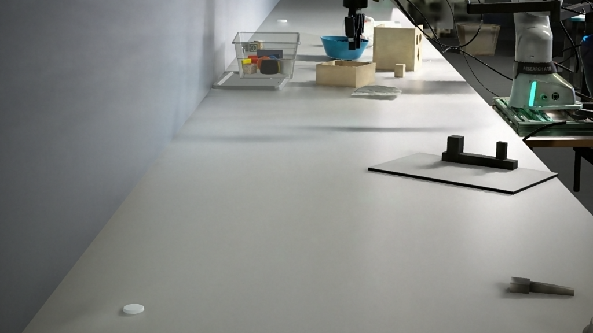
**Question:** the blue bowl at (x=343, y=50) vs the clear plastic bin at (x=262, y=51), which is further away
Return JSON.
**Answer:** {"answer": "blue bowl"}

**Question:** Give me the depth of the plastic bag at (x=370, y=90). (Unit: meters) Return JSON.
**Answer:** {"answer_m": 3.02}

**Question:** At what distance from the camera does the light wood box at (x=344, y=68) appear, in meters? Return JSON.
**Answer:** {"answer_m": 3.10}

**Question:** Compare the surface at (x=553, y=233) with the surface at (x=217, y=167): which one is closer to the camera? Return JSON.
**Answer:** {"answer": "surface at (x=553, y=233)"}

